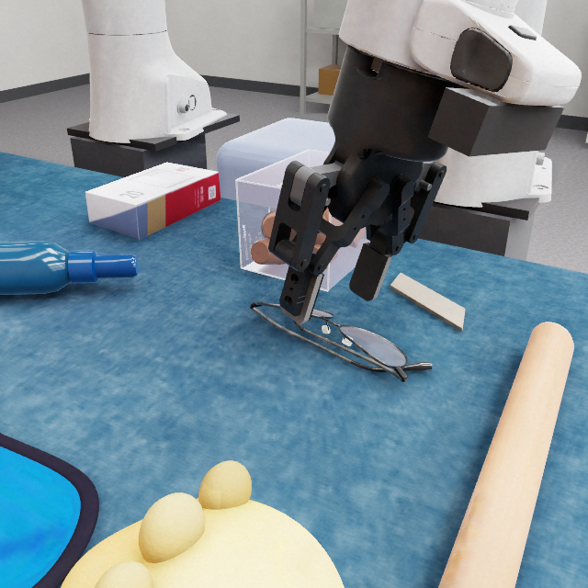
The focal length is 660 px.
Tell me how far into the scene the point at (209, 104) sits, measured from the camera. -> 103.5 cm.
Tell me how far into the scene the light tan wooden rod at (488, 558) sits, measured from the camera. -> 26.9 cm.
Tell me how far into the scene the point at (28, 395) sits, measured from the camera. -> 41.2 cm.
Tell me how far into the scene the eyeglasses at (367, 341) sits, measured from the camera. -> 43.0 cm.
Tell me how far into the scene the blue bottle at (45, 273) sits, measured from the camera. -> 50.5 cm.
Tell me how far into the scene the beige slab at (407, 289) sits, measured from the camera. -> 52.9 cm.
